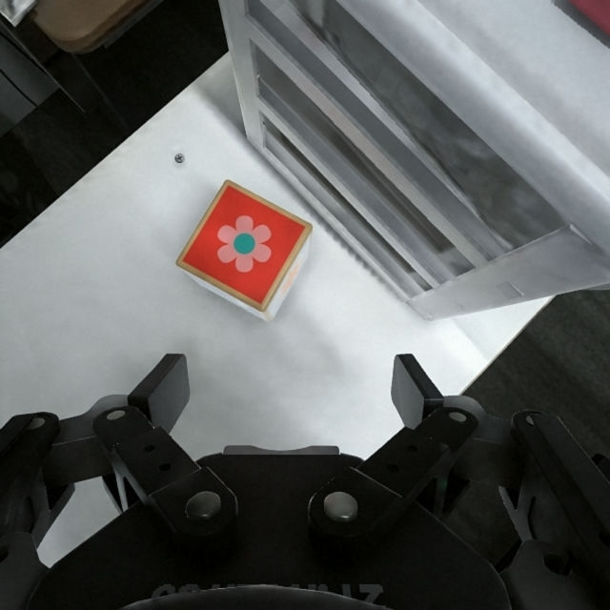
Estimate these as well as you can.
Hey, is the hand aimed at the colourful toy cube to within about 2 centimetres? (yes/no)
No.
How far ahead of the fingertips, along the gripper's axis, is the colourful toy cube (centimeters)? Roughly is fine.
Approximately 6 centimetres.
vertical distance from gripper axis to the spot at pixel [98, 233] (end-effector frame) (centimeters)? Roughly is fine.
4 centimetres up.
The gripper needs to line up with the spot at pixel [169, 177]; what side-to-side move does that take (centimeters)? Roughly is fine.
9 centimetres left.
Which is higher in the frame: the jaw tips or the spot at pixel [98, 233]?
The spot at pixel [98, 233].
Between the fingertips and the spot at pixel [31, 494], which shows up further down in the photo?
The spot at pixel [31, 494].
